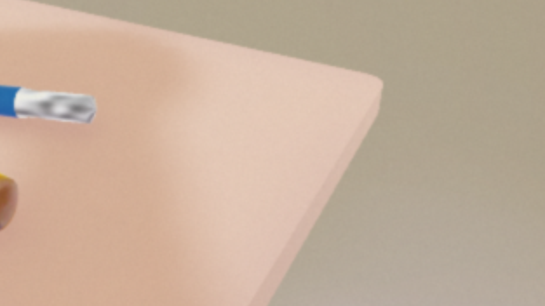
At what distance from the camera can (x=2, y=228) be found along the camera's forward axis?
26.5 cm

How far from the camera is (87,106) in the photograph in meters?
0.33

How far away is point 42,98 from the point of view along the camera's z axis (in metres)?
0.33

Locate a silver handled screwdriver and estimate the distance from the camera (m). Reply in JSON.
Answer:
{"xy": [47, 105], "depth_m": 0.333}

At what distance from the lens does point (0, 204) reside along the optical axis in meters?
0.26

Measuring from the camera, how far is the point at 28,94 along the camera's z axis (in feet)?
1.10
